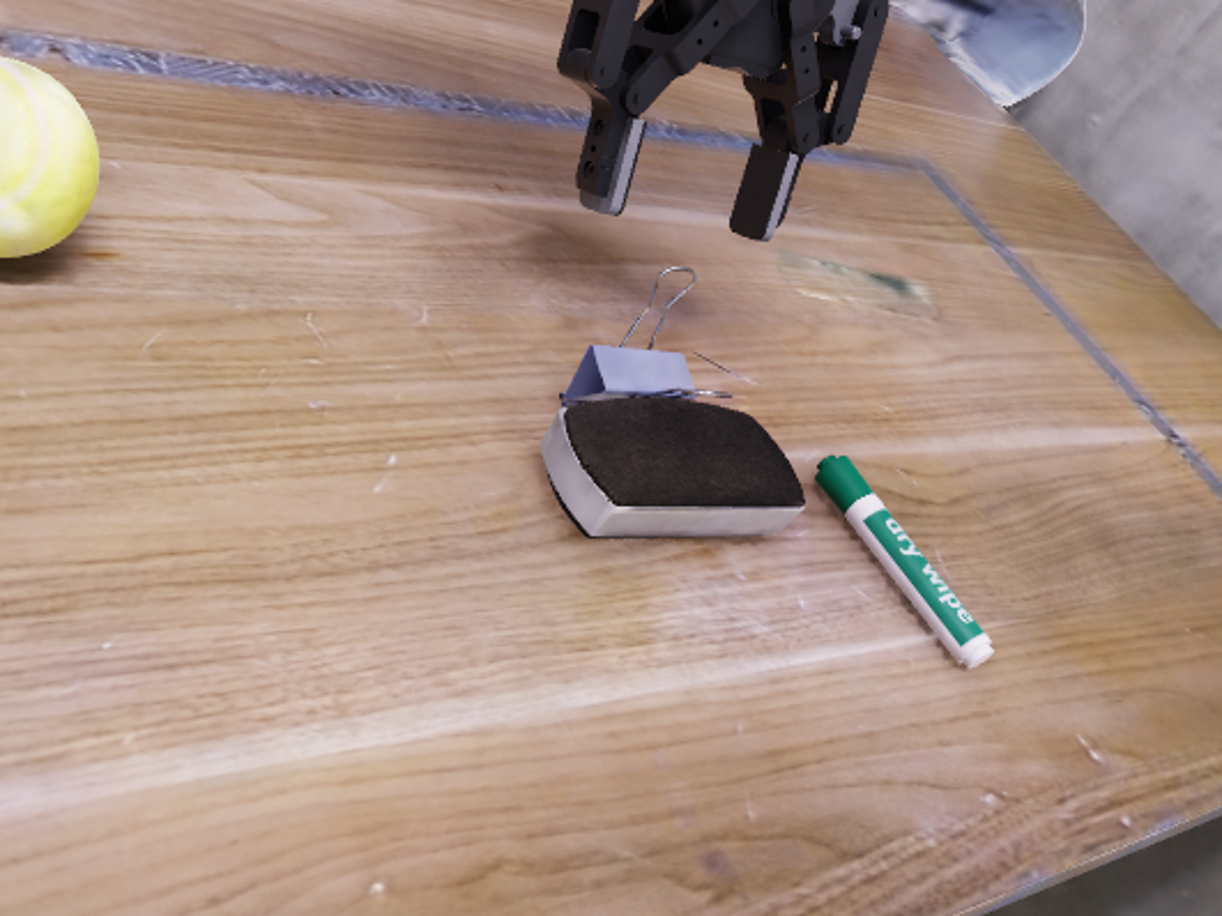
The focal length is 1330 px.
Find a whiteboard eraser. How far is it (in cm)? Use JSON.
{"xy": [716, 454], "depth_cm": 55.1}
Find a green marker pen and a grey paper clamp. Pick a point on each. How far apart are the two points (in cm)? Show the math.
Green marker pen: at (875, 523), depth ≈ 59.7 cm
Grey paper clamp: at (663, 369), depth ≈ 57.2 cm
Difference across the image ≈ 11.9 cm
Depth difference = 59.7 − 57.2 = 2.5 cm
Distance = √(difference across the image² + depth difference²) = √(11.9² + 2.5²) = 12.2 cm
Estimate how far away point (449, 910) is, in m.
0.385
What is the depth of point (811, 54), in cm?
52.7
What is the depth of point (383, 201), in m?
0.616
